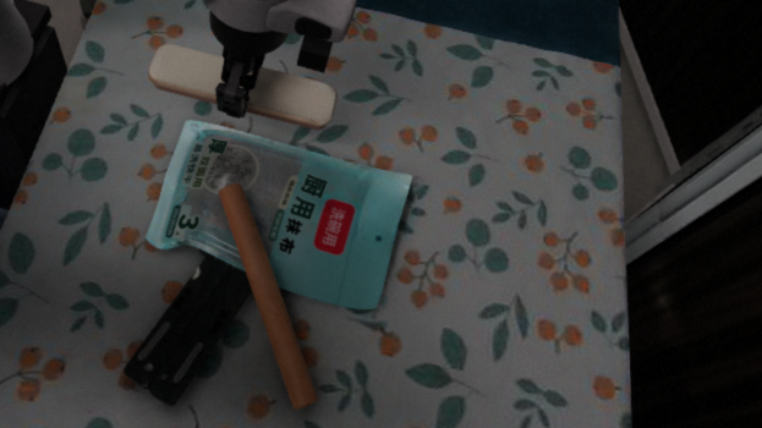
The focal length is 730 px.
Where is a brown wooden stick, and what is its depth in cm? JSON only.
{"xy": [258, 264], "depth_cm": 75.3}
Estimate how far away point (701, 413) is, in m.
1.145
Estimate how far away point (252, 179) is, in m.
0.819
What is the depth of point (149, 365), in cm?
72.2
